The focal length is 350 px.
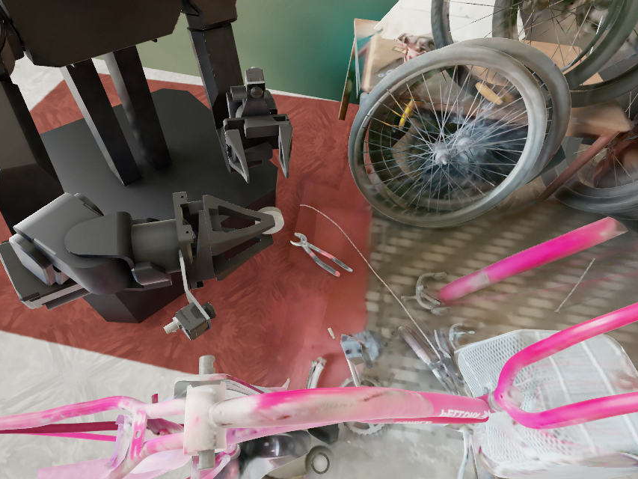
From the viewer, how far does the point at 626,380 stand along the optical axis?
0.640 m

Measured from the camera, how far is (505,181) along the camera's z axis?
3.764 feet

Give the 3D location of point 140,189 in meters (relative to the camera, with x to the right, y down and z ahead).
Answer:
(-0.487, -0.135, 0.941)

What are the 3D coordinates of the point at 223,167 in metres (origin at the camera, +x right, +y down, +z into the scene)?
(-0.282, -0.212, 1.022)

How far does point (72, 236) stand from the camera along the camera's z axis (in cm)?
32.3

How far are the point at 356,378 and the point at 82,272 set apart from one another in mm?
756

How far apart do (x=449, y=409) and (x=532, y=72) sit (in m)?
0.934

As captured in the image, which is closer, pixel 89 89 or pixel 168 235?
pixel 168 235

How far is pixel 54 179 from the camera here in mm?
536

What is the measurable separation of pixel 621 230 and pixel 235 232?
40.56 inches

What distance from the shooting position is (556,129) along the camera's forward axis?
106.3cm

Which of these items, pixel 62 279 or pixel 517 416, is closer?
pixel 62 279

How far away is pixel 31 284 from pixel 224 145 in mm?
510

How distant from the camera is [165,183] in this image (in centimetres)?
96.3

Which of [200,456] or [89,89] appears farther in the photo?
[89,89]

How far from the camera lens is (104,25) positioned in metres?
0.563

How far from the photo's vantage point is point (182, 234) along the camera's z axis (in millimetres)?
328
